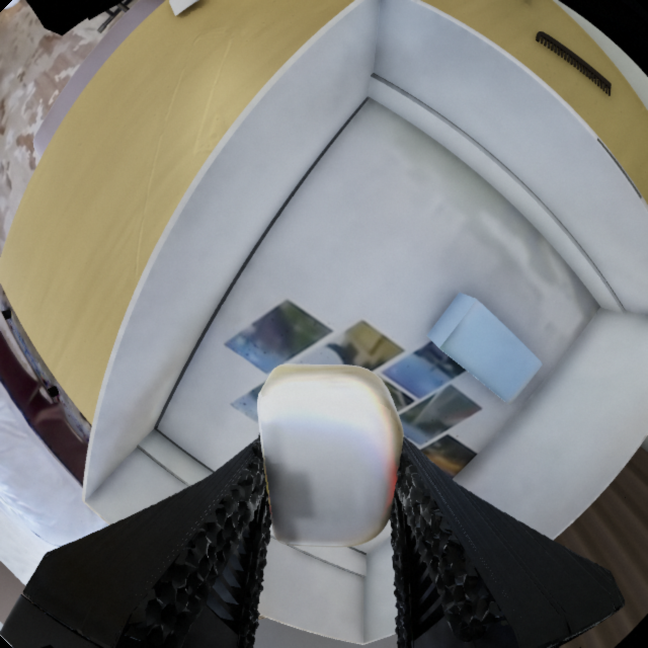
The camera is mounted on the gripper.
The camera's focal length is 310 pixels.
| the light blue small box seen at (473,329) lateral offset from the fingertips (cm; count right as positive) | 7.3 |
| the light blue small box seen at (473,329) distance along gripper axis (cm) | 7.1 |
